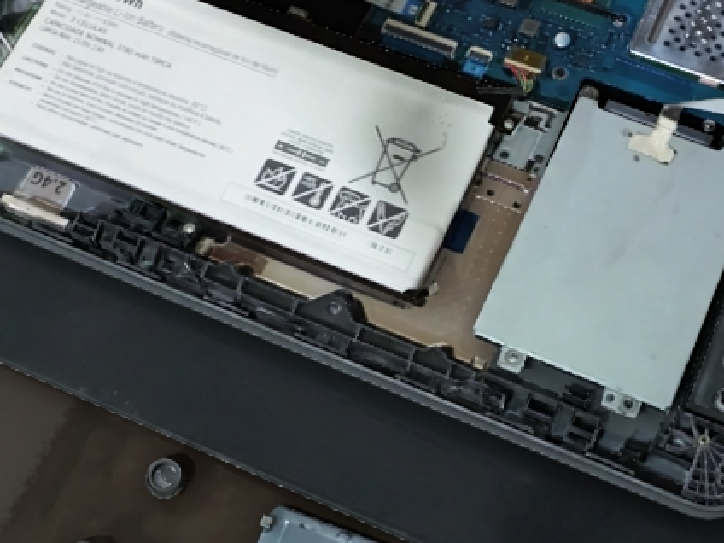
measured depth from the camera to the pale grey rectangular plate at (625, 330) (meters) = 0.49
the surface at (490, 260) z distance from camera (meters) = 0.51
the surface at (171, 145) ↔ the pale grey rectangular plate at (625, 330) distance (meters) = 0.18
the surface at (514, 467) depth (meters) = 0.49
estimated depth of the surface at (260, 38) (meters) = 0.55
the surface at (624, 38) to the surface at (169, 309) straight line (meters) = 0.20
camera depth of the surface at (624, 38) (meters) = 0.55
